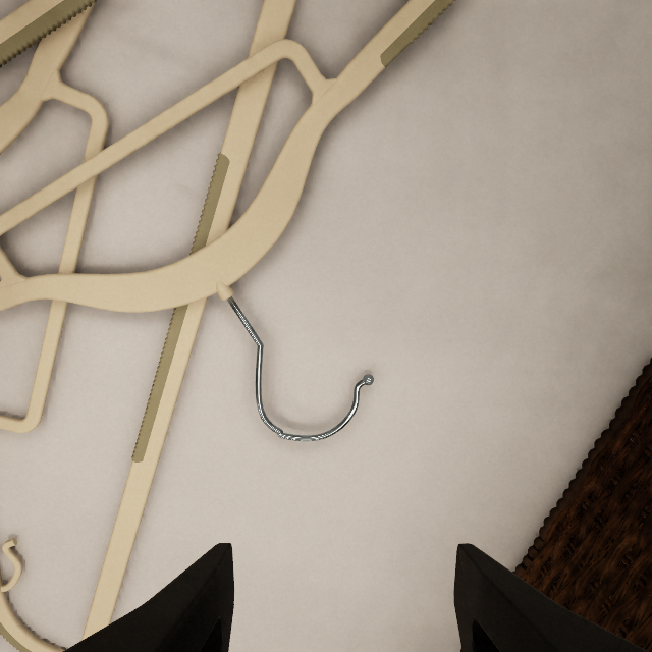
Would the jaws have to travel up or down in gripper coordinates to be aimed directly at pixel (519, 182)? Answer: The gripper should go up.
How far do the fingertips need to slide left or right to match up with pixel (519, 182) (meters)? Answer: Probably 0.077 meters to the right.
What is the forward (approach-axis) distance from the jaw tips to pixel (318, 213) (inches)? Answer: 6.1 inches or so.
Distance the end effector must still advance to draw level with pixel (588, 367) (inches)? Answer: Around 6.0 inches to go.
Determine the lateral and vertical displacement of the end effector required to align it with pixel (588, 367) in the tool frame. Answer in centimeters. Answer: Move the gripper 11.6 centimeters to the right and 1.4 centimeters down.
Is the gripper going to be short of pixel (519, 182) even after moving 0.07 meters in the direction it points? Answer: yes
